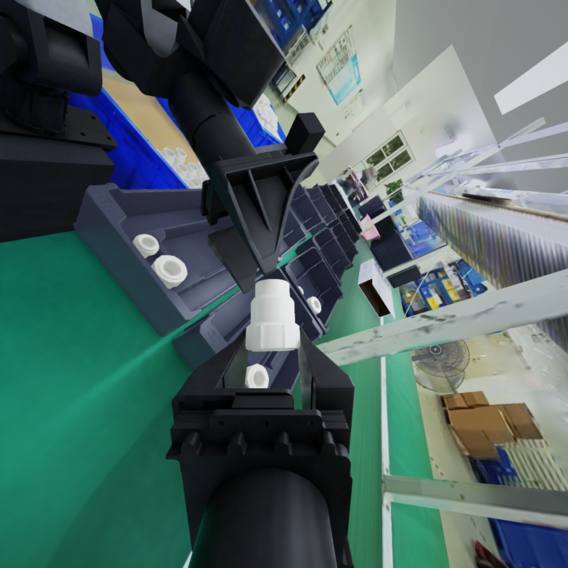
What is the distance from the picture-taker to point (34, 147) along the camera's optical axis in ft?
0.95

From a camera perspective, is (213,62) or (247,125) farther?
(247,125)

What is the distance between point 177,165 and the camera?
56.8 cm

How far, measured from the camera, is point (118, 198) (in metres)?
0.29

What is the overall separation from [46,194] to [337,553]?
0.55 meters

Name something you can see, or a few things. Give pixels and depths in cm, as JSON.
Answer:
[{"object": "white cardboard box", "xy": [366, 277], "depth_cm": 116.5}, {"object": "black bin", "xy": [333, 259], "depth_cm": 95.7}, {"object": "white fitting", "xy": [272, 313], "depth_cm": 15.8}]

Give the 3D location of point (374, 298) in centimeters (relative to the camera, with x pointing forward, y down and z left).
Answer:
(130.3, 9.3, -57.3)

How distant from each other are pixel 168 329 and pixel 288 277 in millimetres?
283

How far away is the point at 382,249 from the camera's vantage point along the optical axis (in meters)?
1.90

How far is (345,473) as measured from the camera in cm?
9.0

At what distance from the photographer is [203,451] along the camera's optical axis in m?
0.09

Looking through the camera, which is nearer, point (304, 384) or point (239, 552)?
point (239, 552)

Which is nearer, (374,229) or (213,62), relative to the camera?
(213,62)

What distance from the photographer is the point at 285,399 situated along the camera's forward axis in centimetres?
10.1

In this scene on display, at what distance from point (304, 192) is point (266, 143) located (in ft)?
1.81

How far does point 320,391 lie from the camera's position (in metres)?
0.11

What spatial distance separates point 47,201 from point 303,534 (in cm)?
54.3

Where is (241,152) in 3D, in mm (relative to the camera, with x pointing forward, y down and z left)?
(194, -124, 40)
